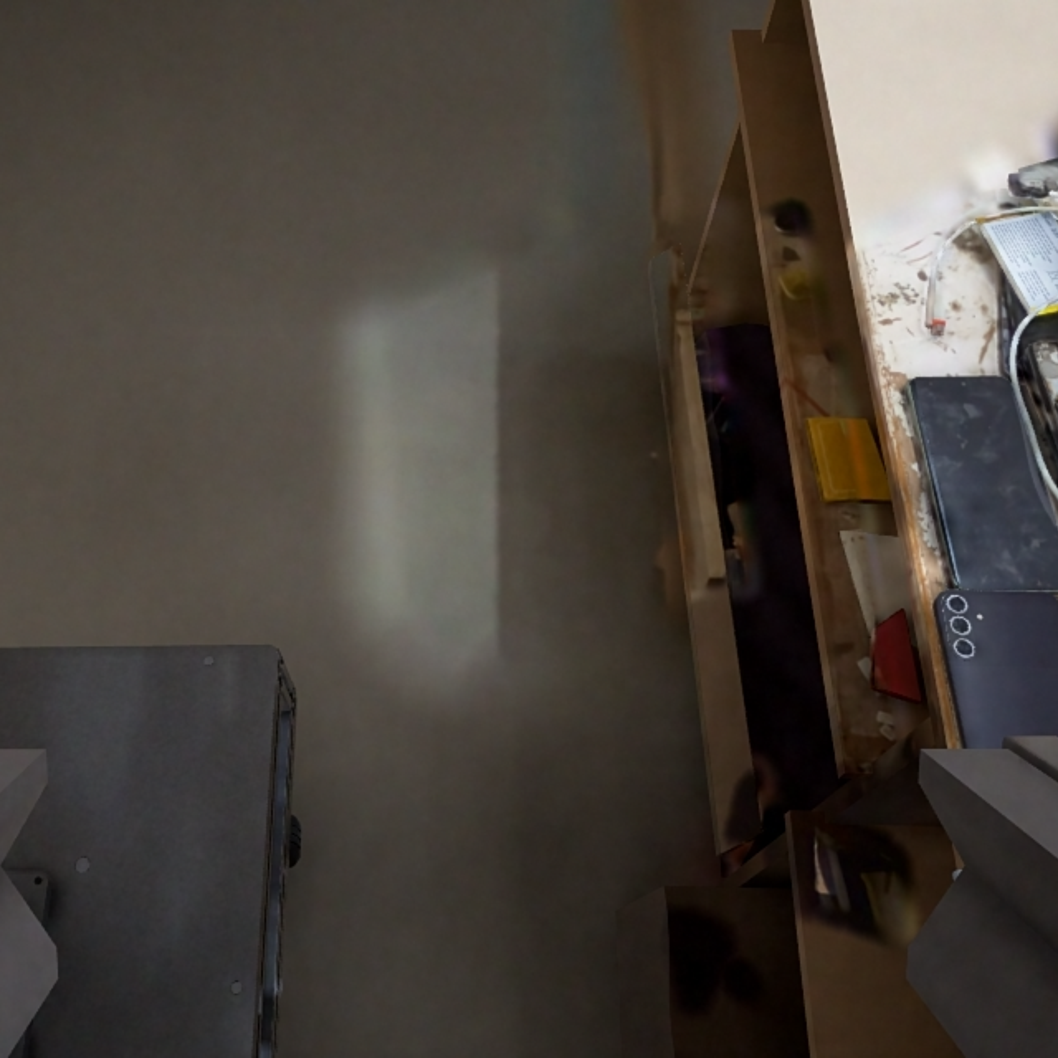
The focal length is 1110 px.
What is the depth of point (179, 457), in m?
1.556
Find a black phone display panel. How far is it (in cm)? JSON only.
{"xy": [949, 415], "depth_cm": 71.9}
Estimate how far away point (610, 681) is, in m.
1.402
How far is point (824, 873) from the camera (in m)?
0.879
